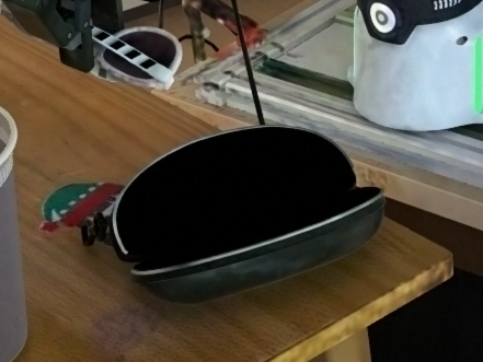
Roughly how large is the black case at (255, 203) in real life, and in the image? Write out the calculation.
Actual size ≈ 16.5 cm
Edge pixels: (114, 247), (354, 173)
Size in the image = sqrt((354 - 114)^2 + (247 - 173)^2) = 251 px
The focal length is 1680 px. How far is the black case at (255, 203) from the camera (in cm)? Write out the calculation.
Depth = focal length * actual size / size in the image = 1680 * 16.5 / 251 = 110.4 cm
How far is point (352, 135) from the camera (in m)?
1.64
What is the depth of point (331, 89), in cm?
169.9
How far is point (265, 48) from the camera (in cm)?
179.0
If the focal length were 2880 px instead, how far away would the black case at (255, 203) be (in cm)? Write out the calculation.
Depth = focal length * actual size / size in the image = 2880 * 16.5 / 251 = 189.3 cm
